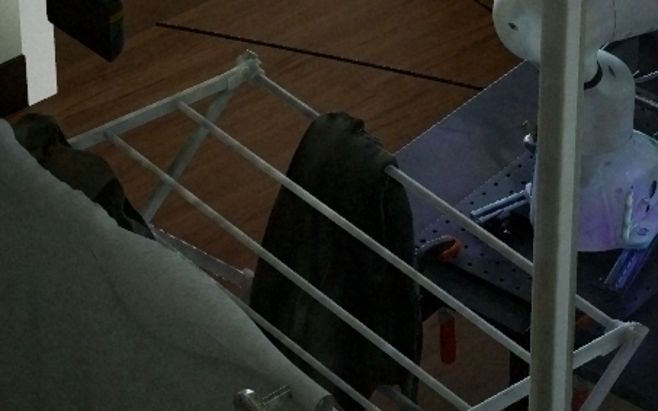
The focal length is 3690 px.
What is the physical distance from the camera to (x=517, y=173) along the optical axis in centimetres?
479.5

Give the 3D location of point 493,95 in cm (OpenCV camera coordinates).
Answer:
(22.0, -14.8, 495.6)

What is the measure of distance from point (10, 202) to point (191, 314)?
0.341 m

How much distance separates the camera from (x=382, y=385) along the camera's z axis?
457.2cm

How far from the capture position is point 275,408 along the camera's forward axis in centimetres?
395.0

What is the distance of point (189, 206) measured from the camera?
19.677ft

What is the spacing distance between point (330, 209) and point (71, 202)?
330mm

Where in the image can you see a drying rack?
[246,67]

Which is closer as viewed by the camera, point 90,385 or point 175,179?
point 90,385

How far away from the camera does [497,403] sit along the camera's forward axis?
400.1cm

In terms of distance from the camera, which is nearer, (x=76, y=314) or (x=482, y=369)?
(x=76, y=314)

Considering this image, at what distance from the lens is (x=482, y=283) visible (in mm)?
4627

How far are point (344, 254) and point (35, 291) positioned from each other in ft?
1.332

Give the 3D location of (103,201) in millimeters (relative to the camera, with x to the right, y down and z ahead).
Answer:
(-258, -5, 4231)

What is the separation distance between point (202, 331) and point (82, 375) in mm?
324

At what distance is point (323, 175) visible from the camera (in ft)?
14.474

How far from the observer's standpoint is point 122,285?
13.289 ft

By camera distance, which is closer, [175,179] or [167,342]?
[167,342]
